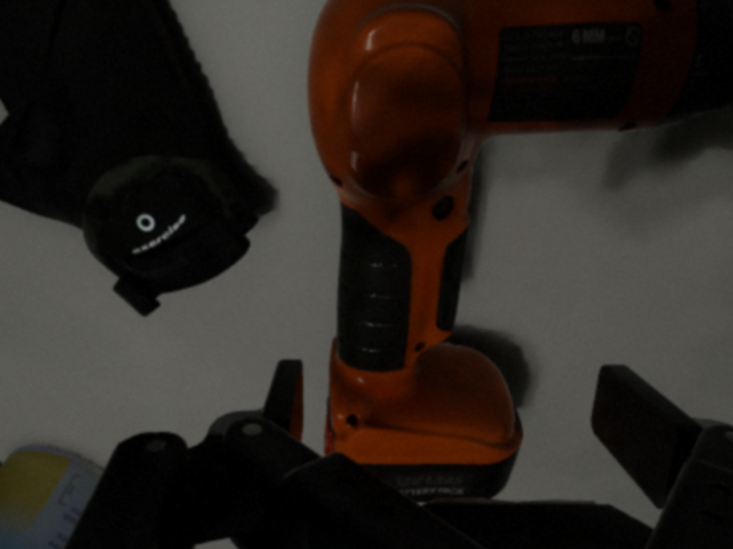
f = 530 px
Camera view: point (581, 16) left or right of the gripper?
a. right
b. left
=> a
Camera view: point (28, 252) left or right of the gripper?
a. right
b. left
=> b
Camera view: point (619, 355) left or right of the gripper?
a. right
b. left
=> a
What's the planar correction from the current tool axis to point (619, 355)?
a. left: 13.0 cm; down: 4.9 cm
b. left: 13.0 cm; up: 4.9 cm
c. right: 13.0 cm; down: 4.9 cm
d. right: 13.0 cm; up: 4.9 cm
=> c
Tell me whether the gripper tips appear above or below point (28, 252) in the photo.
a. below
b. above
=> a
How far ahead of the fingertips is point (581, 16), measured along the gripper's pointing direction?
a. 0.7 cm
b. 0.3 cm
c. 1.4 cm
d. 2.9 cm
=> d
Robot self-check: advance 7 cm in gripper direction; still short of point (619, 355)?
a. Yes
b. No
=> a
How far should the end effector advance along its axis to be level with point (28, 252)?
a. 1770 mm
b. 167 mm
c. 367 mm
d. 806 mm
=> b
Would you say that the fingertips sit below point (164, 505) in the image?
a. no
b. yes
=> a
